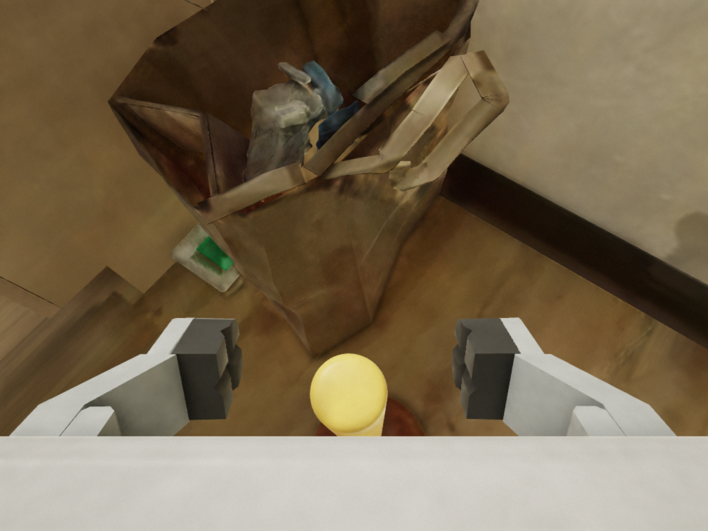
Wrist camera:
Prompt: How distant is the spot at (157, 402) from the spot at (15, 201)? Give it in millimetres.
Response: Roughly 481 mm.

Prompt: What's the depth to the spot at (54, 408)? Give it in millimetres.
Response: Estimated at 74 mm.

Prompt: Which is farther away in this picture, the spot at (189, 117) or the spot at (625, 357)?
Response: The spot at (625, 357), it's more distant.

Prompt: Camera-to-spot at (157, 402) range? Give it in millimetres.
Response: Close to 89 mm.

Prompt: Which sits in front relative to the camera, the spot at (341, 478) or the spot at (15, 201)?
Response: The spot at (341, 478) is closer to the camera.

Prompt: Straight-line distance, the spot at (189, 117) to the spot at (54, 408)? Give it in millimetres.
Response: About 333 mm, straight-line.

